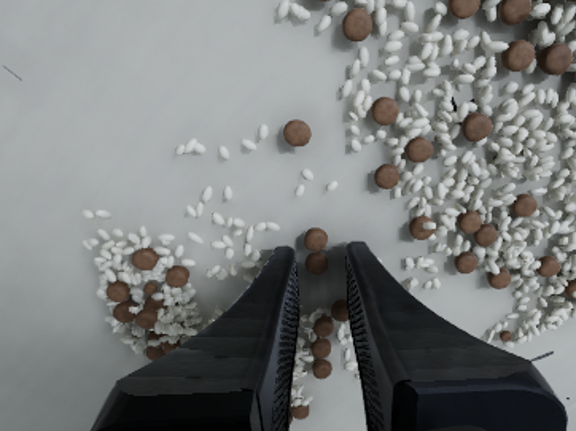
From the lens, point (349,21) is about 8.8 cm away.
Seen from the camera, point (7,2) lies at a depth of 9.5 cm.
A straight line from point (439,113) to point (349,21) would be 3.5 cm long.
